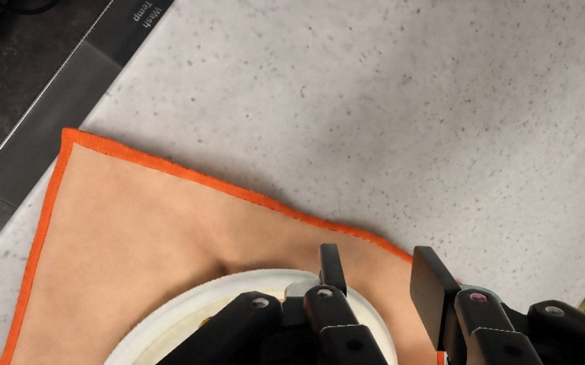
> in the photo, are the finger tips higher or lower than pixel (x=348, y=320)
Higher.
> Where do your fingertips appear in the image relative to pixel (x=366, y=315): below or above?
Above.
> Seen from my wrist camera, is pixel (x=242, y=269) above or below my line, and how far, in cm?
2.4 centimetres down.
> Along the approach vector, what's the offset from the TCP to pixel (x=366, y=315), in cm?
5.6 centimetres.
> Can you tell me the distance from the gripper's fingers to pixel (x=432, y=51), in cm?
13.9 centimetres.
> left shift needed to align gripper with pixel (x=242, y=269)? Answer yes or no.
Yes.
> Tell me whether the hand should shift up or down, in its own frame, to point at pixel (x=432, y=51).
Up.
